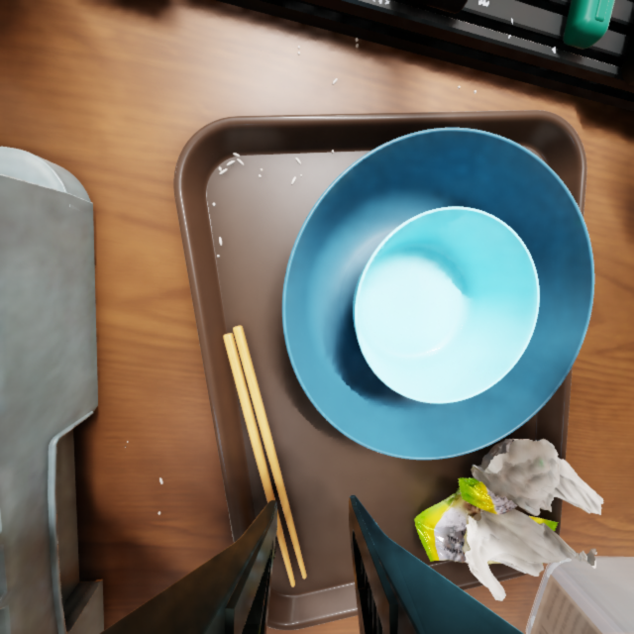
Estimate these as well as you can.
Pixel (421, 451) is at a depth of 15.5 cm.
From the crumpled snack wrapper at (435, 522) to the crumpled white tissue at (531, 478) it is 9.2 cm.
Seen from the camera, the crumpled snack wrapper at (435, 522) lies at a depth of 21.0 cm.
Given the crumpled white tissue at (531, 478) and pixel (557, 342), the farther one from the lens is the crumpled white tissue at (531, 478).
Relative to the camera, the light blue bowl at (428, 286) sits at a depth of 18.1 cm.
